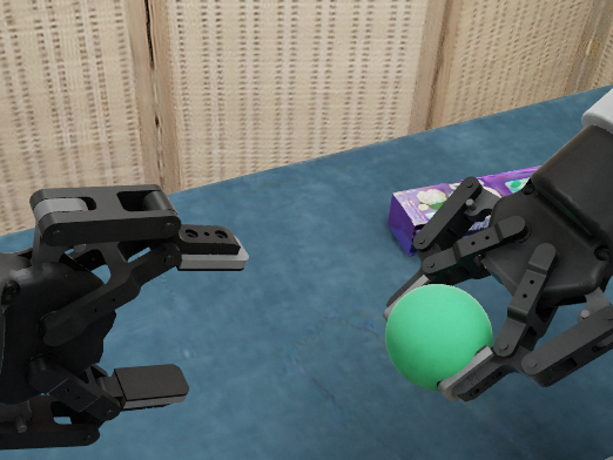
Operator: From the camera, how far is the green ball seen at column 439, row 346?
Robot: 17.0 inches
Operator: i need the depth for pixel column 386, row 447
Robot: 24.6 inches
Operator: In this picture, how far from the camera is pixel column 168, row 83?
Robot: 51.8 inches
